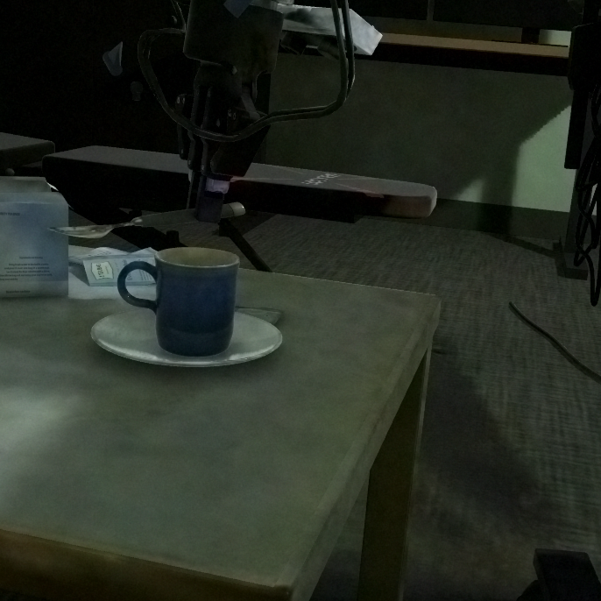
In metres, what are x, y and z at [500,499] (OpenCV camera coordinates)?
(0.318, 0.317, 1.472)

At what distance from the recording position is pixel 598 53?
32.23 inches

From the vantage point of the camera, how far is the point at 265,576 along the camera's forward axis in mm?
412

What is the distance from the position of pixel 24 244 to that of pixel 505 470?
1.03 metres

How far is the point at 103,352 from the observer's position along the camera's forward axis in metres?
0.68

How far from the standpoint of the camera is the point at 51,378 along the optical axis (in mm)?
628

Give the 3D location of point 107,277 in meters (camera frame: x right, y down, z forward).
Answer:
(-0.181, -0.022, 0.876)

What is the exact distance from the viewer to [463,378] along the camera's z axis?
2.02m

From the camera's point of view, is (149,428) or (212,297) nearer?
(149,428)

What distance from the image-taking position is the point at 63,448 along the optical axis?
0.52 m

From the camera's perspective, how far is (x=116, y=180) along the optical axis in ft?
6.38

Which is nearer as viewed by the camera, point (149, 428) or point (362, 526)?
point (149, 428)

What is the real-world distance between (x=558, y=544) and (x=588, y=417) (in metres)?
0.55

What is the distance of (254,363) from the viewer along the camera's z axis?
0.69 metres

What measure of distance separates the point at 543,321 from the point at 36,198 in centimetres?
193.7

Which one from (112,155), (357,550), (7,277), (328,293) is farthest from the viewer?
(112,155)

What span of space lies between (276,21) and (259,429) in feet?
1.11
